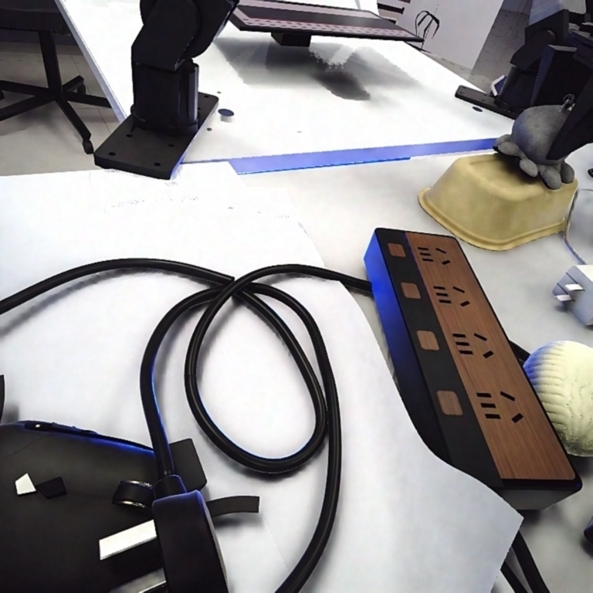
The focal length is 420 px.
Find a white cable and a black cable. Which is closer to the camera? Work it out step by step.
White cable: at (564, 238), depth ~ 45.0 cm
Black cable: at (233, 287), depth ~ 27.3 cm
Depths: 27.3 < 45.0
Closer to the camera: black cable
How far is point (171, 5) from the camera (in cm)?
33.4
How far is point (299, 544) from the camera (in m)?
0.19
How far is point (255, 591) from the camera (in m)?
0.17
